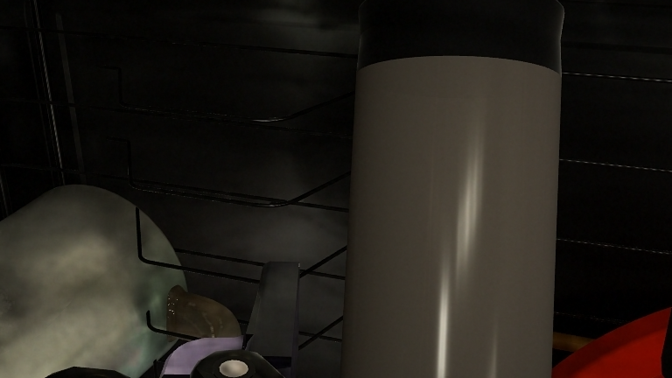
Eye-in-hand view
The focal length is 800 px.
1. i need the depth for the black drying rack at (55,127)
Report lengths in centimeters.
roughly 29.9cm
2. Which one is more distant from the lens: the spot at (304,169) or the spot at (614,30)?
the spot at (304,169)
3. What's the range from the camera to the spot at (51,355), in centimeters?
roughly 24.3cm
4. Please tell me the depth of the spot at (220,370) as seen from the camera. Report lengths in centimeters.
roughly 11.0cm
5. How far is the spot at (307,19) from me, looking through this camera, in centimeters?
roughly 27.5cm
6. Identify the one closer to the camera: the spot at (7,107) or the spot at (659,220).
the spot at (659,220)
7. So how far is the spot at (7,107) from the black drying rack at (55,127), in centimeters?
roughly 2.7cm
